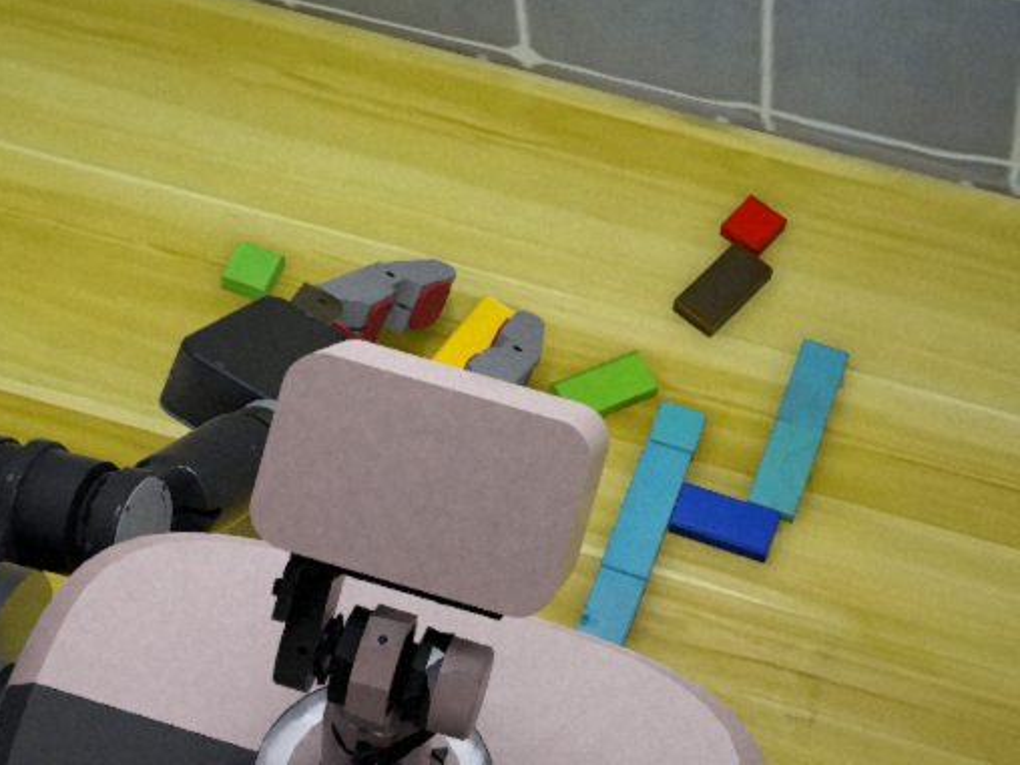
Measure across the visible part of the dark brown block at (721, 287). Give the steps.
Actual size ~ 3.2 cm
Edge pixels: (704, 271), (740, 306)
Apparent size = sqrt((740 - 704)**2 + (306 - 271)**2) = 50 px
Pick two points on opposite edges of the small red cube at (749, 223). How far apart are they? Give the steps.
Actual size ~ 3.1 cm
Edge pixels: (733, 211), (772, 241)
Apparent size = sqrt((772 - 733)**2 + (241 - 211)**2) = 49 px
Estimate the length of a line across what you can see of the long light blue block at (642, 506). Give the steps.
Actual size ~ 2.8 cm
Edge pixels: (624, 500), (670, 517)
Apparent size = sqrt((670 - 624)**2 + (517 - 500)**2) = 49 px
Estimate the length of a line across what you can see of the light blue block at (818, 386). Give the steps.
Actual size ~ 2.9 cm
Edge pixels: (791, 377), (837, 393)
Apparent size = sqrt((837 - 791)**2 + (393 - 377)**2) = 49 px
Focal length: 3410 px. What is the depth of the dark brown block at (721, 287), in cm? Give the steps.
Depth = focal length * actual size / apparent size = 3410 * 3.2 / 50 = 218.2 cm
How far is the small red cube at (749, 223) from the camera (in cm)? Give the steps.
Depth = focal length * actual size / apparent size = 3410 * 3.1 / 49 = 215.7 cm
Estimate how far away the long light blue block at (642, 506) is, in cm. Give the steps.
Depth = focal length * actual size / apparent size = 3410 * 2.8 / 49 = 194.9 cm
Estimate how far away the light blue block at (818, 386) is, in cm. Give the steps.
Depth = focal length * actual size / apparent size = 3410 * 2.9 / 49 = 201.8 cm
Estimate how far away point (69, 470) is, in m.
1.648
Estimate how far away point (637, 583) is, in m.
1.952
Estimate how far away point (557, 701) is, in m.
1.298
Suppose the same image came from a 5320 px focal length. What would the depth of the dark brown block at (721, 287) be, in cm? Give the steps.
Depth = focal length * actual size / apparent size = 5320 * 3.2 / 50 = 340.5 cm
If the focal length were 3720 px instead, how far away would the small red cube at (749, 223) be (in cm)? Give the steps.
Depth = focal length * actual size / apparent size = 3720 * 3.1 / 49 = 235.3 cm
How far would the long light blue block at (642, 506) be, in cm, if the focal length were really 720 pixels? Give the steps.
Depth = focal length * actual size / apparent size = 720 * 2.8 / 49 = 41.1 cm
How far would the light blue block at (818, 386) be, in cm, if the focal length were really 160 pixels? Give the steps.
Depth = focal length * actual size / apparent size = 160 * 2.9 / 49 = 9.5 cm
